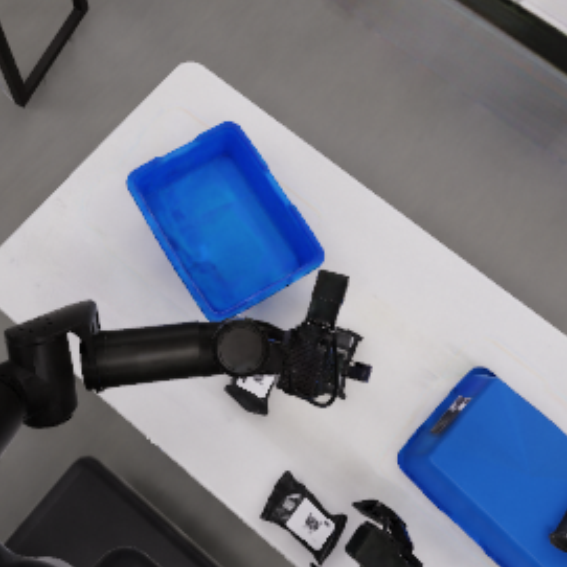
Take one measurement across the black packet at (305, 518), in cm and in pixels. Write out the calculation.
True size ~ 12.7 cm
Edge pixels: (272, 493), (336, 543)
Size in the image = sqrt((336 - 272)**2 + (543 - 493)**2) = 81 px
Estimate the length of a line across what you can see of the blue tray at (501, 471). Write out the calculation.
True size ~ 22.9 cm
Edge pixels: (464, 531), (562, 429)
Size in the image = sqrt((562 - 464)**2 + (531 - 429)**2) = 141 px
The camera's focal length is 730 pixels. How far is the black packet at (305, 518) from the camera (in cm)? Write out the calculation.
Depth = focal length * true size / size in the image = 730 * 12.7 / 81 = 114.5 cm
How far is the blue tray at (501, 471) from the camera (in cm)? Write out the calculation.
Depth = focal length * true size / size in the image = 730 * 22.9 / 141 = 118.6 cm
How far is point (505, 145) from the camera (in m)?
2.254
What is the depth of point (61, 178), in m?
2.192
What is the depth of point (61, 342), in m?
0.898
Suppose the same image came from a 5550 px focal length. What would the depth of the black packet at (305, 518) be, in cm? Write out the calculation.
Depth = focal length * true size / size in the image = 5550 * 12.7 / 81 = 870.2 cm
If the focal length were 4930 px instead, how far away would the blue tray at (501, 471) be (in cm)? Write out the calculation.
Depth = focal length * true size / size in the image = 4930 * 22.9 / 141 = 800.7 cm
